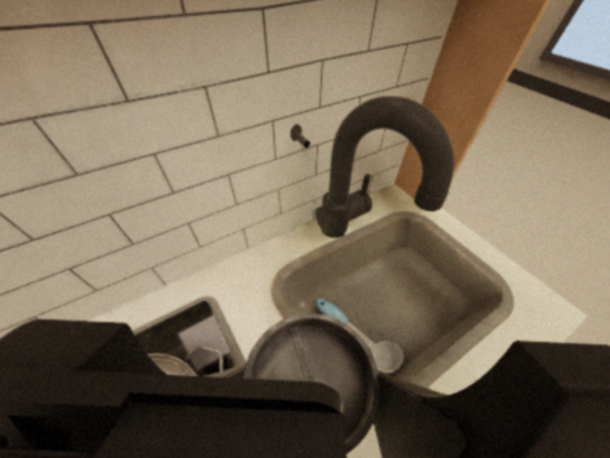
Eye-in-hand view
Q1. Depth reading at the spot at x=95, y=60? In metres, please.
A1. ~0.157 metres

Q2. distance camera the spot at x=217, y=16
In metres, please.
A2. ~0.175 metres

Q3. I want to know how far the spot at x=95, y=60 is from the spot at x=490, y=306. In metres, please.
A3. ~0.399 metres

